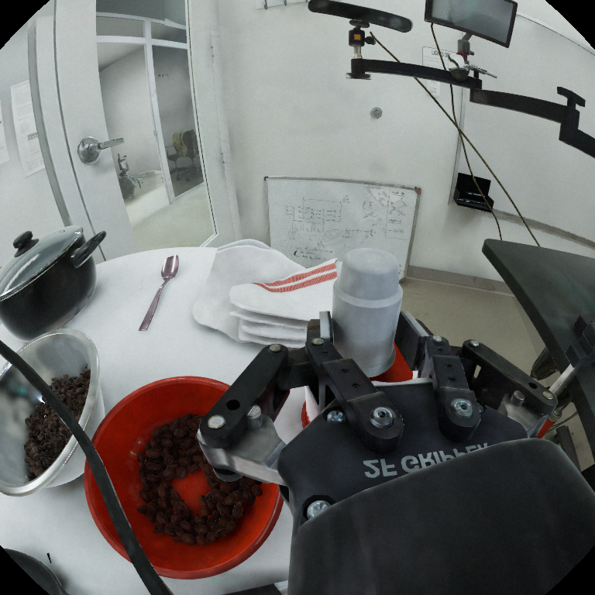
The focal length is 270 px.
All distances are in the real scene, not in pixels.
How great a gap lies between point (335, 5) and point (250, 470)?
1.799 ft

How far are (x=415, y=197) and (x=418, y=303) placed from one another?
1.973 feet

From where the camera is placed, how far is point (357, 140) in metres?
1.199

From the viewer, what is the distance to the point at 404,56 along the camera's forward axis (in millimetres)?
834

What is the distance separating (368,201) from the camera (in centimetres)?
138.6

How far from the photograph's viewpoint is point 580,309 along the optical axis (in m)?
0.163

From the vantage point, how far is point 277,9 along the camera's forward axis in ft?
2.598

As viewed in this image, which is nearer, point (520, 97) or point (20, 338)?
point (520, 97)

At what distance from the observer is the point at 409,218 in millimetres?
1360

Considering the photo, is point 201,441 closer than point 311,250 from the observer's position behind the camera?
Yes

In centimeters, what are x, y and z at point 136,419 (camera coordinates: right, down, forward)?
(-14.3, 10.9, 19.0)

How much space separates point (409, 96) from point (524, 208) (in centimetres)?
89.6

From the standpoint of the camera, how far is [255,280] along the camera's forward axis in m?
0.362

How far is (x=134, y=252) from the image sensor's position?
89.9 centimetres

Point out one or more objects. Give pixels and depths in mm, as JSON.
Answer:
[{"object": "cookware", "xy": [47, 245], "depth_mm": 305}, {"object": "black pot", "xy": [25, 318], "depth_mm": 266}]

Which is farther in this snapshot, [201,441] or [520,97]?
[520,97]

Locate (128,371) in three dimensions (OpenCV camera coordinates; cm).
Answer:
(-20.8, 9.1, 27.5)

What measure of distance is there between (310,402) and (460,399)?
128mm
